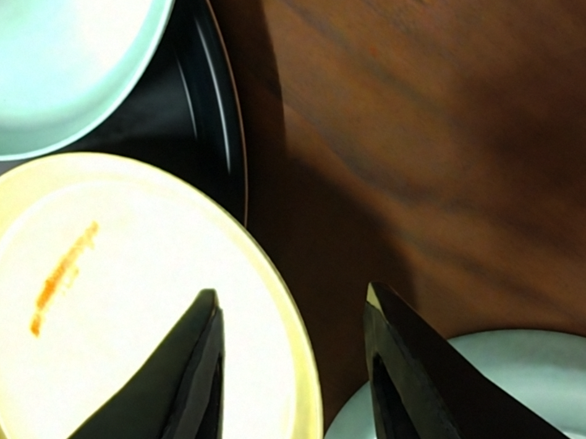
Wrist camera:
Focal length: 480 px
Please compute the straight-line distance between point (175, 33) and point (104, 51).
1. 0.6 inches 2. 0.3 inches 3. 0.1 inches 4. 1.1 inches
4
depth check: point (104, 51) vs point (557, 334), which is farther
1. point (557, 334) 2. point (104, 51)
1
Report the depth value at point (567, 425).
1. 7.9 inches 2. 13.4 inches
1
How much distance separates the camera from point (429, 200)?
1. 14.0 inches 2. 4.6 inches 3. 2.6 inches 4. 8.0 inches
4
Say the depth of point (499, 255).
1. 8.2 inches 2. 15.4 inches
1
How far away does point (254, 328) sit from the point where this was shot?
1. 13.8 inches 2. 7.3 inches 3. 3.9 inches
2
